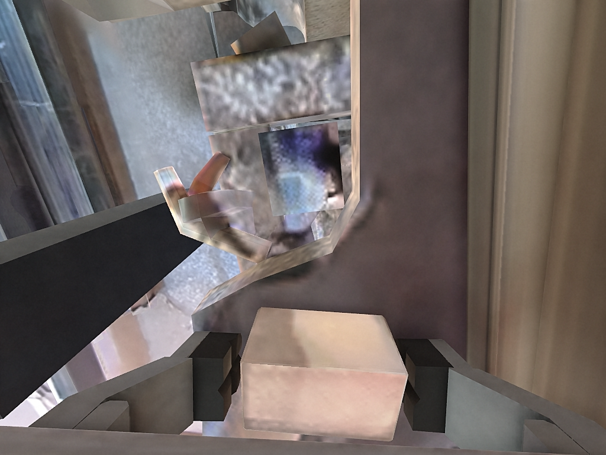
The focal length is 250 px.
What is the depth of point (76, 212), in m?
0.714
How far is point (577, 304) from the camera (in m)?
0.060
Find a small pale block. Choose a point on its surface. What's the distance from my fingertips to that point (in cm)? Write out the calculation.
Where the fingertips would meet: at (316, 353), depth: about 8.4 cm
Small pale block: at (328, 380), depth: about 5.9 cm
Ahead = object depth - fingertip depth = 5.9 - 8.4 = -2.5 cm
Right of the fingertips: about 0.2 cm
Down from the fingertips: about -0.6 cm
Total distance = sqrt(ahead^2 + right^2 + down^2) = sqrt((-2.5)^2 + 0.2^2 + (-0.6)^2) = 2.6 cm
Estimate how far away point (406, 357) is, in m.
0.070
